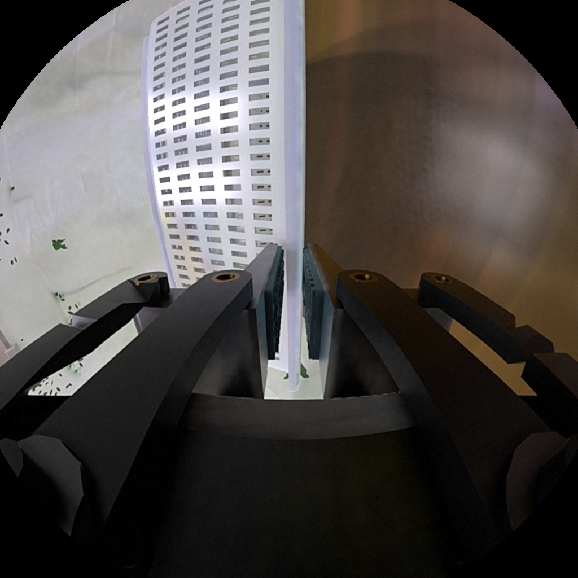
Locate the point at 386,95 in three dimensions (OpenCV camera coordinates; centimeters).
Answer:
(10.3, -20.3, 16.3)

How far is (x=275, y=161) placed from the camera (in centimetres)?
9.2

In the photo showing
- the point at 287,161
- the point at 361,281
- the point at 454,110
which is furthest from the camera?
the point at 454,110

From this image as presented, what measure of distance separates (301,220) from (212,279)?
6.1cm

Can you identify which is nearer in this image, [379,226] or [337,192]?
[379,226]

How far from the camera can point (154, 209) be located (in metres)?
0.135

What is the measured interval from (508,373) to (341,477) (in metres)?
0.279

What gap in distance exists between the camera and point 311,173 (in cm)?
30.0

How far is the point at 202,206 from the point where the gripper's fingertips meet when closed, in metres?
0.061

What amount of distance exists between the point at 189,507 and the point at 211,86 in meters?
0.136

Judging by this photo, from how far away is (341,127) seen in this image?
226mm

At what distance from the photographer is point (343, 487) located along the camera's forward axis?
0.50 inches

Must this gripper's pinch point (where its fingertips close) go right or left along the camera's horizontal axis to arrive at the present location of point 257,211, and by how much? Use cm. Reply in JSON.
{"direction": "left", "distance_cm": 1.8}

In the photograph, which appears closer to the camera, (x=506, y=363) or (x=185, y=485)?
(x=185, y=485)

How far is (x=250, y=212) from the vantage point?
0.360ft

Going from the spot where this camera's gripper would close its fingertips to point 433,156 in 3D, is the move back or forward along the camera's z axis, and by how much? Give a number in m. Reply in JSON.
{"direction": "forward", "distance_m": 0.048}

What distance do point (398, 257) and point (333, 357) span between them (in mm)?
231

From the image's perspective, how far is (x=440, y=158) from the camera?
155 mm

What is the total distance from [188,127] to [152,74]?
5.1 centimetres

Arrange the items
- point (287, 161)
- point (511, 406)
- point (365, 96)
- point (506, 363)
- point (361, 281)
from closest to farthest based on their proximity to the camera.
point (511, 406), point (361, 281), point (287, 161), point (506, 363), point (365, 96)

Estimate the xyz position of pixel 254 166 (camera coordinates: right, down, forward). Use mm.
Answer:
(-16, -58, 96)

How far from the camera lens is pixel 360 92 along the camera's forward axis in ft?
0.599

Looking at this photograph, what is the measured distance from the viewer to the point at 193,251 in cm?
13.4

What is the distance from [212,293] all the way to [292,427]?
0.025m

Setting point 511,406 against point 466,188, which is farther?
point 466,188

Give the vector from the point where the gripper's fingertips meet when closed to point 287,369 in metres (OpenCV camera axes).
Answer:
(-0.004, 0.076, 0.065)

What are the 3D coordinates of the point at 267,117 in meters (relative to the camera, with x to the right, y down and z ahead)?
(-0.010, -0.076, 0.081)
